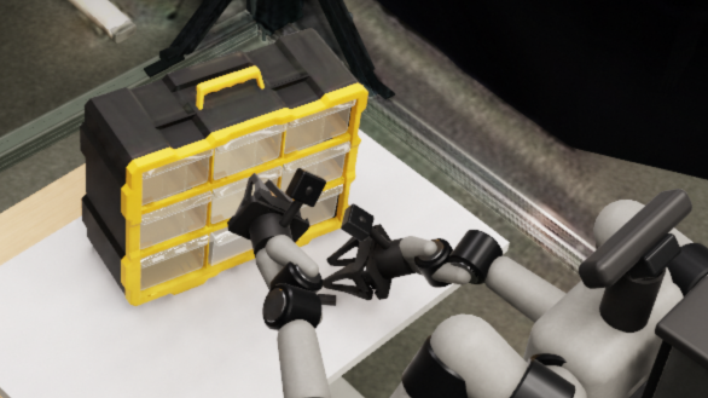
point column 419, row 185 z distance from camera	2.8 meters.
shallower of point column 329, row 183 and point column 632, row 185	Point column 329, row 183.
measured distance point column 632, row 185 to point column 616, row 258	1.9 meters.
